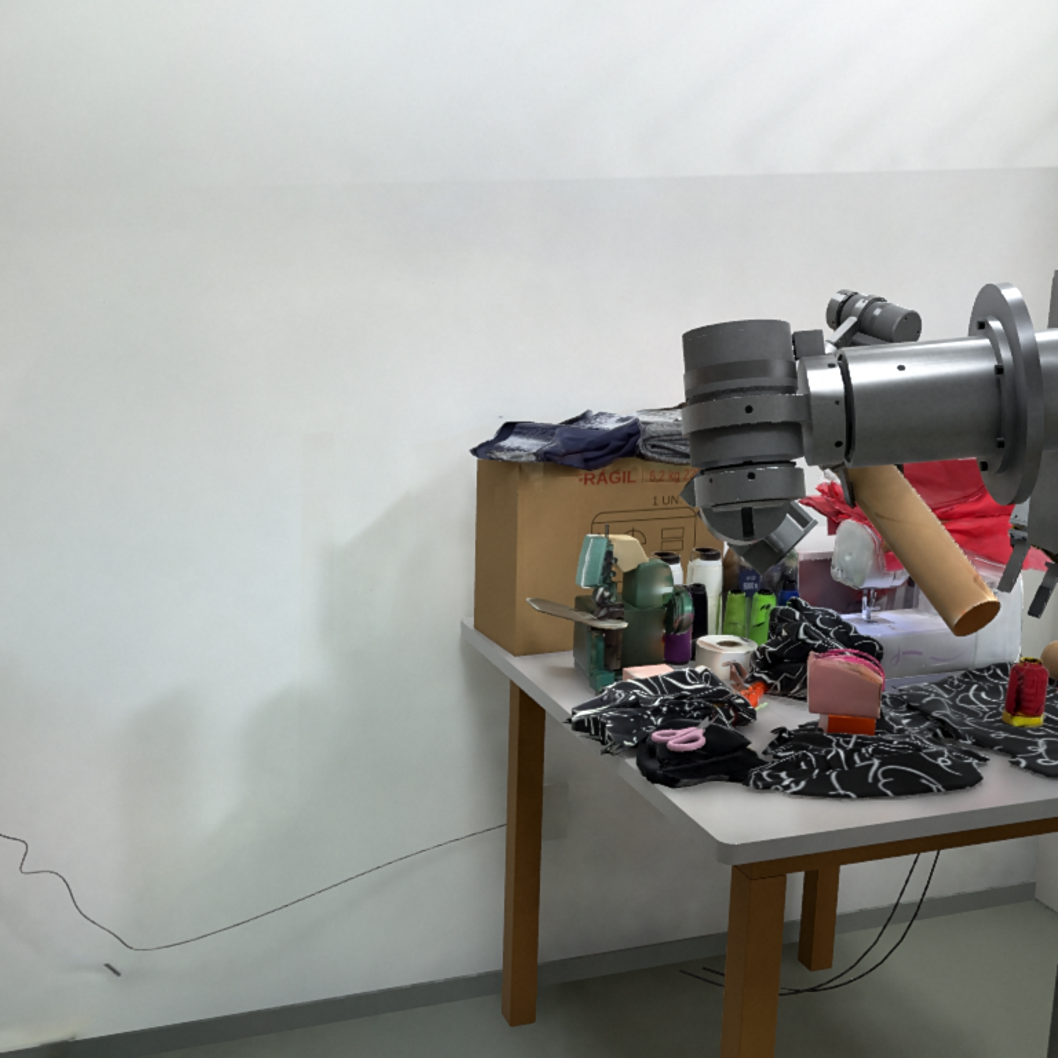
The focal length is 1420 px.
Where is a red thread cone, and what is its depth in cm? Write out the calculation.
Position in the image: (1028, 692)
Edges: (1021, 727), (1031, 657)
Apparent size = sqrt((1031 - 1021)^2 + (727 - 657)^2) = 71 px
Real size: about 10.8 cm
Distance = focal length * real size / apparent size = 1420 * 10.8 / 71 = 216.0 cm
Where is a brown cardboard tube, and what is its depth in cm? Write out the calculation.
Position in the image: (960, 612)
Edges: (899, 560), (943, 527)
Apparent size = sqrt((943 - 899)^2 + (560 - 527)^2) = 55 px
Real size: about 7.5 cm
Distance = focal length * real size / apparent size = 1420 * 7.5 / 55 = 193.6 cm
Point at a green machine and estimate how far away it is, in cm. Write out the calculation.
Position in the image: (608, 613)
Edges: (573, 637), (669, 566)
Apparent size = sqrt((669 - 573)^2 + (637 - 566)^2) = 119 px
Real size: about 20.5 cm
Distance = focal length * real size / apparent size = 1420 * 20.5 / 119 = 244.6 cm
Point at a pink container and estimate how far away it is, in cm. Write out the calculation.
Position in the image: (832, 695)
Edges: (807, 683), (884, 683)
Apparent size = 884 - 807 = 77 px
Real size: about 10.6 cm
Distance = focal length * real size / apparent size = 1420 * 10.6 / 77 = 195.5 cm
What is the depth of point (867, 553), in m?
2.306
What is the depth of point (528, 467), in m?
2.380
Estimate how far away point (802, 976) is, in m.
2.984
